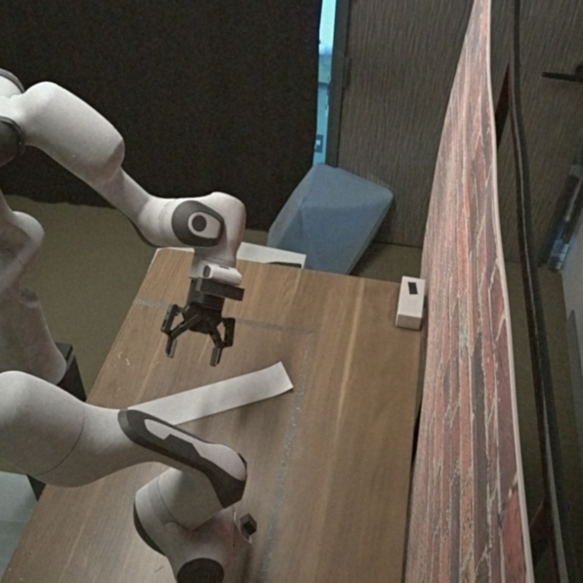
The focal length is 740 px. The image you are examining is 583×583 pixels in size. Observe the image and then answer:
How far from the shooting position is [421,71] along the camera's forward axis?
2.774 m

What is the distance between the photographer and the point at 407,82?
9.239 feet

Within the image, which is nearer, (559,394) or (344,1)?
(344,1)

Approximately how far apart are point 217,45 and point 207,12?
0.133 metres

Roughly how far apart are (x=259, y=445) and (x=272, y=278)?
0.516 meters

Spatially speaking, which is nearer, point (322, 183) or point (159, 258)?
point (159, 258)

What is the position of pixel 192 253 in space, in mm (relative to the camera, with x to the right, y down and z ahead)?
(-270, -104, 2009)

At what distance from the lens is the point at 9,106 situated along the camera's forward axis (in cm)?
120.7

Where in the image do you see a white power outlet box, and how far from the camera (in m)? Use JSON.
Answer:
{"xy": [412, 319], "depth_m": 1.812}

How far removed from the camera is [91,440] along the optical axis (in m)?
0.942

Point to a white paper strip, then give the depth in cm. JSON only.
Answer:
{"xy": [187, 407], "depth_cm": 164.6}

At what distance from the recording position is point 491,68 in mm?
2717

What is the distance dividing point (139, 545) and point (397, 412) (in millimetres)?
620

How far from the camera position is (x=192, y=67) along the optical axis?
9.453ft

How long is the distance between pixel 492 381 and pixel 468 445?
0.412 feet

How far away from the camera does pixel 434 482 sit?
3.585ft

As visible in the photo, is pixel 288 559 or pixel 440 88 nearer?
pixel 288 559

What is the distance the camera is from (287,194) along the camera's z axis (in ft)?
10.600

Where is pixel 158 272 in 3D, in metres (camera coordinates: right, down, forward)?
(-0.353, -0.051, 1.953)
